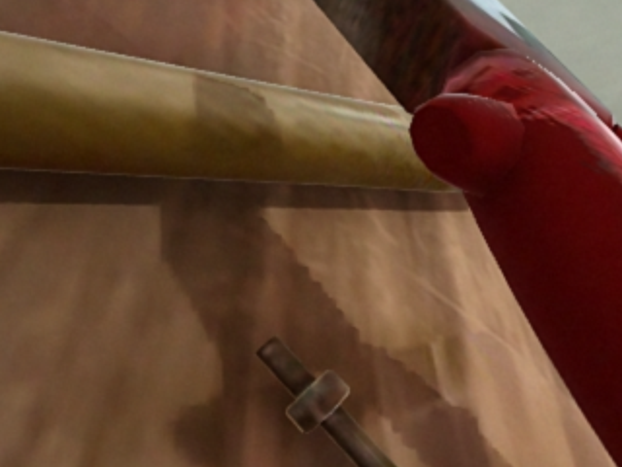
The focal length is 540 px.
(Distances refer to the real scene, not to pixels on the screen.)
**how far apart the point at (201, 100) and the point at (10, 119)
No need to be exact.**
3 cm

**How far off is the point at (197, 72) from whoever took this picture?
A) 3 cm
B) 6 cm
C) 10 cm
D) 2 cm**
C)

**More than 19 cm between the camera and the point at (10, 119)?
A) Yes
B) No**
B)

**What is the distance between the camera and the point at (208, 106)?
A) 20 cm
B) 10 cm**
B)

